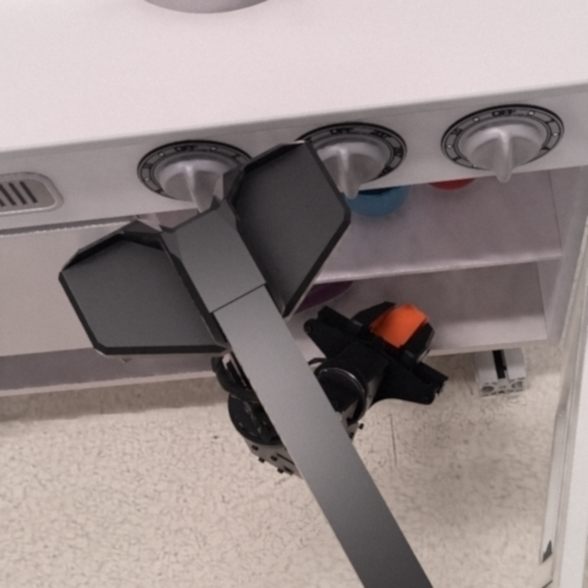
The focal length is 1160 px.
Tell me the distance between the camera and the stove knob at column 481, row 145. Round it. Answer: The stove knob at column 481, row 145 has a depth from the camera of 56 cm.
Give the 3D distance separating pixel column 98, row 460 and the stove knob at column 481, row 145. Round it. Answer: The actual distance between pixel column 98, row 460 and the stove knob at column 481, row 145 is close to 55 cm.
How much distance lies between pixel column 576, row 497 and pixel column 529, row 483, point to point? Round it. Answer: Measured point to point, pixel column 576, row 497 and pixel column 529, row 483 are 41 cm apart.
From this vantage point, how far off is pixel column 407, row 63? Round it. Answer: The estimated depth of pixel column 407, row 63 from the camera is 54 cm.
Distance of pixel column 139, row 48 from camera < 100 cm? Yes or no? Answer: Yes.
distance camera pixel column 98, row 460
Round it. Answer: The camera's distance to pixel column 98, row 460 comes out to 100 cm.
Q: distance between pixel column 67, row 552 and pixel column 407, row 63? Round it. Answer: From pixel column 67, row 552 to pixel column 407, row 63 it is 59 cm.
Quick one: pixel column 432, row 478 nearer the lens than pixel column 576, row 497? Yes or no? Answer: No.
